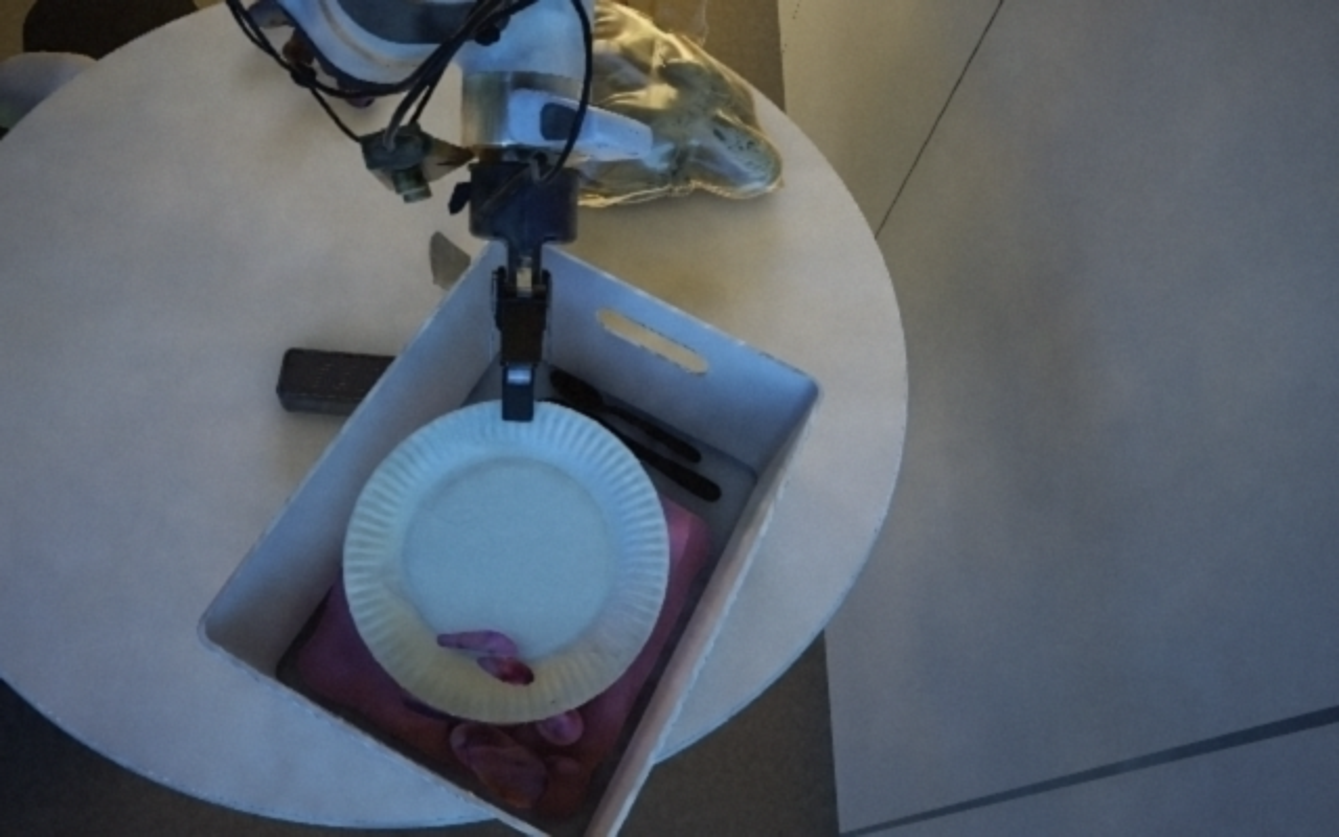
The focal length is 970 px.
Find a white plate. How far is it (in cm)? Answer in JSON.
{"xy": [563, 526], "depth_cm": 69.9}
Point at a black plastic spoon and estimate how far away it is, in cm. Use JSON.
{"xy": [563, 381], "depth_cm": 89.1}
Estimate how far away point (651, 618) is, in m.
0.696
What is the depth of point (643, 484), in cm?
69.8
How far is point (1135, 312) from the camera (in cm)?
99.5
